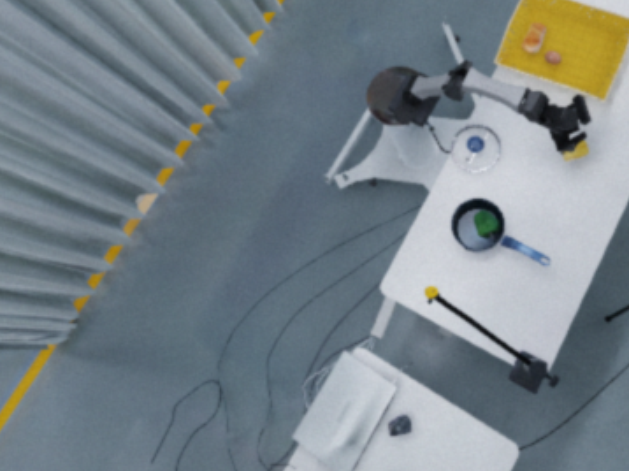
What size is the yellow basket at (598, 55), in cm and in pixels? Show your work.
Real size ≈ 41.6 cm
Edges: (509, 22), (623, 62)
Size in pixels = √((623 − 509)² + (62 − 22)²) = 121 px
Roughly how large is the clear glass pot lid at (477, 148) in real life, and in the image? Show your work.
Real size ≈ 16.7 cm
Edges: (451, 148), (500, 148)
Size in pixels = 500 − 451 = 49 px
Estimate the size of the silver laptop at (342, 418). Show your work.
Real size ≈ 30.8 cm
Edges: (319, 458), (372, 370)
Size in pixels = √((372 − 319)² + (458 − 370)²) = 103 px
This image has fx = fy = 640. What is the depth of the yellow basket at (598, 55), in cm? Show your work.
Depth = focal length × real size / size in pixels = 640 × 41.6 / 121 = 220.0 cm
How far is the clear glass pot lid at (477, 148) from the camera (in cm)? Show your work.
Depth = focal length × real size / size in pixels = 640 × 16.7 / 49 = 218.1 cm
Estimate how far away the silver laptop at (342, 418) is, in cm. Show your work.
Depth = focal length × real size / size in pixels = 640 × 30.8 / 103 = 191.4 cm
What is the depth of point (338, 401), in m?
2.028
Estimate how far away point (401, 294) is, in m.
2.116
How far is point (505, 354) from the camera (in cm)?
201.8
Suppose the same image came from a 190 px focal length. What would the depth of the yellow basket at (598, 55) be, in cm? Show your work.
Depth = focal length × real size / size in pixels = 190 × 41.6 / 121 = 65.3 cm
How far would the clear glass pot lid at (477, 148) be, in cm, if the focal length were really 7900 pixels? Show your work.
Depth = focal length × real size / size in pixels = 7900 × 16.7 / 49 = 2692.4 cm
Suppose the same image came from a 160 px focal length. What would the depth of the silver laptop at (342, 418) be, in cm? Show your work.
Depth = focal length × real size / size in pixels = 160 × 30.8 / 103 = 47.8 cm
